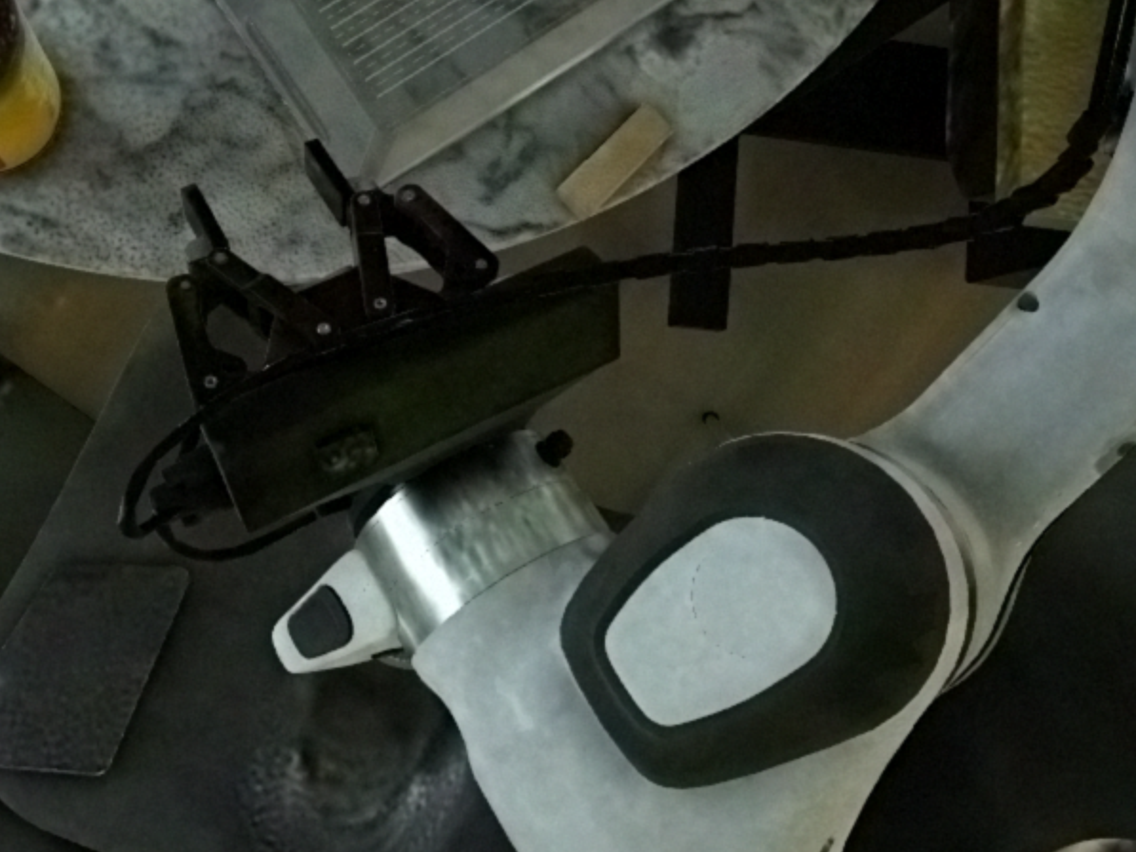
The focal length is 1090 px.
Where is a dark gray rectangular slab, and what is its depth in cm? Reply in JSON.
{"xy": [78, 721], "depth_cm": 83.6}
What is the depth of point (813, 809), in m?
0.31
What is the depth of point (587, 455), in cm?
140.8
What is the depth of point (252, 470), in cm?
31.5
